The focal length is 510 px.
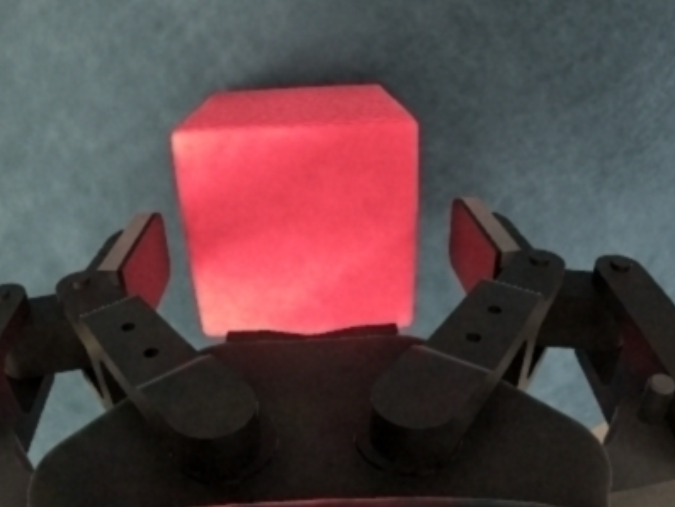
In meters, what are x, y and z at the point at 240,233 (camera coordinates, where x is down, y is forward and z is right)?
(-0.006, 0.150, -0.028)

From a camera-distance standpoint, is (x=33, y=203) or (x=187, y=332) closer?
(x=33, y=203)

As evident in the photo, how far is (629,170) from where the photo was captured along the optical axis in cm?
22.8

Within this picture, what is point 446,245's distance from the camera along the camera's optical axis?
9.34 inches

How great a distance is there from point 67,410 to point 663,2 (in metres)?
0.392

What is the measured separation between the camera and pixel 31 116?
194 millimetres

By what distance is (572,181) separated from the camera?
0.227 m

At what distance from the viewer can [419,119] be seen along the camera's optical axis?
0.209 metres

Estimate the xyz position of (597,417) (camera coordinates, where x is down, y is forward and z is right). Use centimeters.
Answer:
(11.5, 30.8, 17.4)

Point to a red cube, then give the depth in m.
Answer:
(300, 220), 0.149 m

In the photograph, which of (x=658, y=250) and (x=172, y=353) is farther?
(x=658, y=250)

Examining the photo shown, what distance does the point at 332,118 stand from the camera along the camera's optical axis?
144mm

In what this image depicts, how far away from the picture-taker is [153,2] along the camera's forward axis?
0.178m

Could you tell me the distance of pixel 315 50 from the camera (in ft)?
0.633

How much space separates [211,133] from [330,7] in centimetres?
8.7

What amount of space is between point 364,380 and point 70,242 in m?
0.196

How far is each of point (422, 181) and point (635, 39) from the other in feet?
0.406

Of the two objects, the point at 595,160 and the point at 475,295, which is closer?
the point at 475,295
